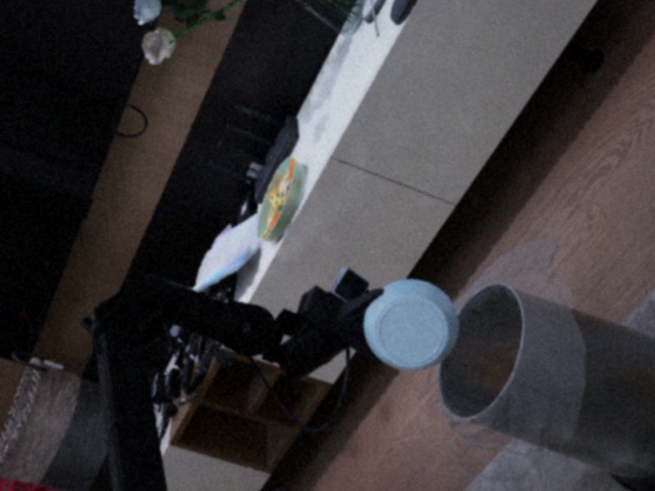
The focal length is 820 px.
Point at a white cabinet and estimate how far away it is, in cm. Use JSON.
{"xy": [468, 40], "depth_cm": 148.8}
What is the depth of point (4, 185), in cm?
208.9
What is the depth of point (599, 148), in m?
1.480
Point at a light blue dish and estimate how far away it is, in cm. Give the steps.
Location: (403, 338)
Edges: (383, 361), (441, 289)
Apparent size = √((441 − 383)² + (361 − 289)²) = 92 px
Actual size ≈ 11.5 cm
Distance = focal length × actual size / apparent size = 820 × 11.5 / 92 = 102.5 cm
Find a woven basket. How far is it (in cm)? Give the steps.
Location: (73, 431)
Edges: (41, 485), (66, 372)
Apparent size = √((66 − 41)² + (485 − 372)²) = 116 px
Actual size ≈ 32.0 cm
Distance = focal length × actual size / apparent size = 820 × 32.0 / 116 = 226.2 cm
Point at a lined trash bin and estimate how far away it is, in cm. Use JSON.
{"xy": [541, 352], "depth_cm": 95.5}
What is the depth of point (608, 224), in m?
1.383
